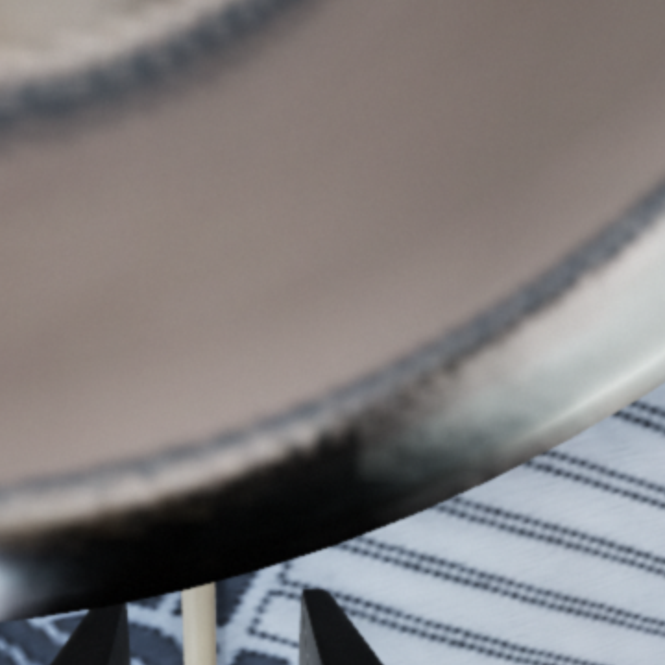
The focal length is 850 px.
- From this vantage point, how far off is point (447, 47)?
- 73 millimetres.
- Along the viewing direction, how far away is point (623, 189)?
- 56 millimetres.
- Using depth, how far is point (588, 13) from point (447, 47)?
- 12 millimetres.
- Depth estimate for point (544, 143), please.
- 62 millimetres.
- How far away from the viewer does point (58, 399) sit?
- 64 millimetres.
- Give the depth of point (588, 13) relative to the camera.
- 65 millimetres.
